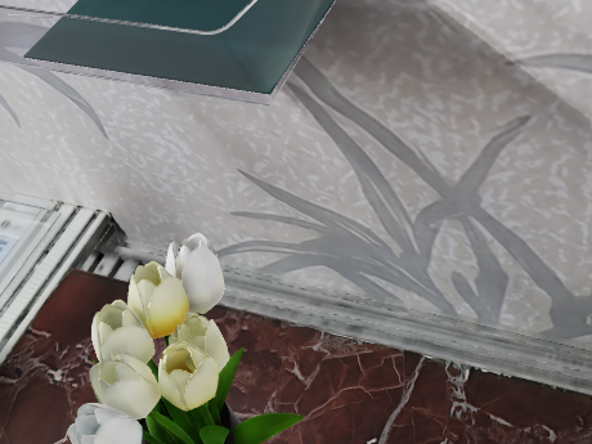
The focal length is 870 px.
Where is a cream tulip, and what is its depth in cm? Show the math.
Pixel: (151, 294)
Opposite edges: (130, 281), (183, 321)
Size in pixels = sqrt((183 - 130)**2 + (321 - 281)**2) = 66 px
Actual size ~ 3.9 cm
Distance from the camera = focal length * actual size / size in pixels = 870 * 3.9 / 66 = 51.4 cm
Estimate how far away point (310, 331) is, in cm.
85.3
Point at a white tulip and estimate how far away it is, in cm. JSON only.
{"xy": [101, 436], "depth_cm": 45.5}
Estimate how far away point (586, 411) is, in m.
0.726
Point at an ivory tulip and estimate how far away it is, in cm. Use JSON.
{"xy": [116, 386], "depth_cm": 46.3}
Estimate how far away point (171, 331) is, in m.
0.497
